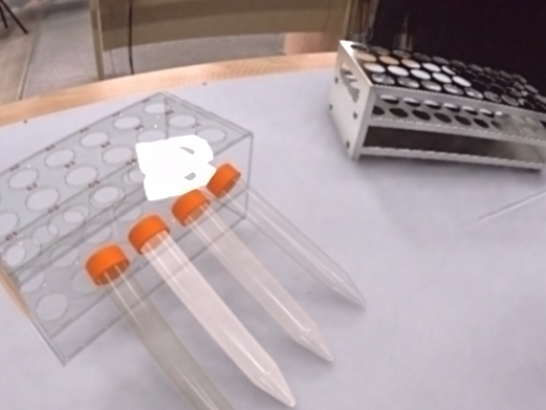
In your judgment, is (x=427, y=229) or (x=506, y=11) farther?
(x=506, y=11)

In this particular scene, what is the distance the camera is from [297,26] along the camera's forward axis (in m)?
1.706

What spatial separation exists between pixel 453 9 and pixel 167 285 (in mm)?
1358

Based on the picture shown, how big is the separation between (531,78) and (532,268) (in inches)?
42.78

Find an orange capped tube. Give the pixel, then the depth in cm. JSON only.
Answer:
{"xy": [274, 382], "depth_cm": 17.4}

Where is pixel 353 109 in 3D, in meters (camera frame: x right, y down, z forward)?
(0.071, -0.083, 0.330)

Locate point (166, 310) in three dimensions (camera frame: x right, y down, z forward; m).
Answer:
(-0.061, 0.060, 0.211)

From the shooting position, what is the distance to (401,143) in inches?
13.58

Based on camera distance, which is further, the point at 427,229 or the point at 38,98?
the point at 38,98

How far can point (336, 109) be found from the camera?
0.379m

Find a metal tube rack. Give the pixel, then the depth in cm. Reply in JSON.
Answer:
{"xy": [435, 133], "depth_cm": 36.8}

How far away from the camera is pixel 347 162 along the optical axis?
1.111ft

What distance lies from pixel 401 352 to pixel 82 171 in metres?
0.270

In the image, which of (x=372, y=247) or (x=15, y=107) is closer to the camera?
(x=372, y=247)

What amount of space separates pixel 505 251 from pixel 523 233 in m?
0.040

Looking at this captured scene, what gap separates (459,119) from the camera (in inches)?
15.87

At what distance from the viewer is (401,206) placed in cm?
30.3

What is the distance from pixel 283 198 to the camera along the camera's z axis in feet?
0.964

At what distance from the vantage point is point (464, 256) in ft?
0.881
